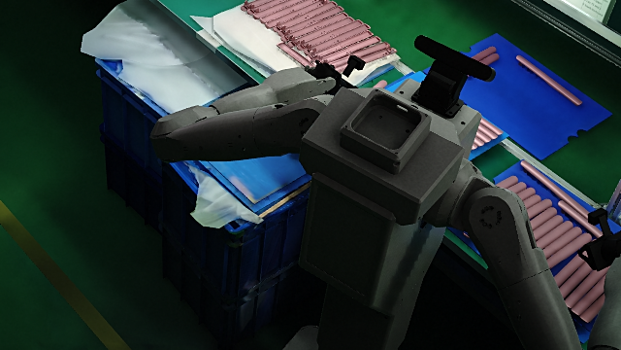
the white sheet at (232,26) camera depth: 2.98m.
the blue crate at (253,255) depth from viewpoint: 2.77m.
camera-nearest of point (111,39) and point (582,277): Point (582,277).
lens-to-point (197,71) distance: 3.05m.
